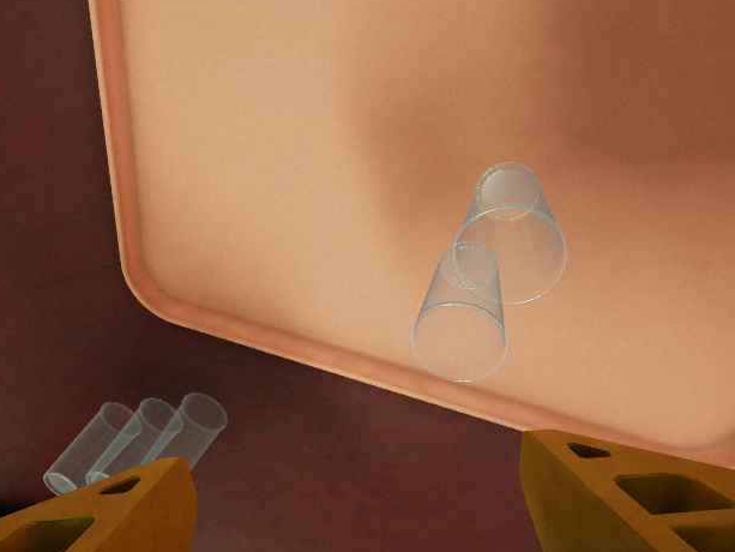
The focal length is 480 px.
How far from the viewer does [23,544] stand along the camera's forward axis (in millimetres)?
69

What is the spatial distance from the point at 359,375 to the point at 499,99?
13.8cm

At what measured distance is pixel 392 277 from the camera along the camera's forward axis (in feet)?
0.707

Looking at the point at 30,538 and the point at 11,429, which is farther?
the point at 11,429

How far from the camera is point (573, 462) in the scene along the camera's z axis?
7.7 centimetres

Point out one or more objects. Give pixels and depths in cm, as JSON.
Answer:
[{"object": "clear cup", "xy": [493, 247], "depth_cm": 17.2}]

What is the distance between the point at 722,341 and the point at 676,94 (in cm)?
10.0

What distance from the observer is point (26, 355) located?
0.318m

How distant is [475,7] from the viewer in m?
0.157

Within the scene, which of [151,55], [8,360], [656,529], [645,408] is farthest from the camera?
[8,360]

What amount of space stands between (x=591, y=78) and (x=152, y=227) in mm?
199

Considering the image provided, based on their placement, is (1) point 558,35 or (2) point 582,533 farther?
(1) point 558,35

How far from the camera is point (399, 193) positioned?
0.195m

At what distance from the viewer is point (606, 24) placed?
0.152 m

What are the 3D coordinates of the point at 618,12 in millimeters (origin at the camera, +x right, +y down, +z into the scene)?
(77, -81, 150)

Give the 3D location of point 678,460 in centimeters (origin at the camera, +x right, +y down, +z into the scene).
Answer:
(4.7, 2.8, 7.6)

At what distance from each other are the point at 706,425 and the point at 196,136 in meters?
0.253

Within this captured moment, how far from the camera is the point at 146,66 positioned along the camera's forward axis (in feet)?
0.636
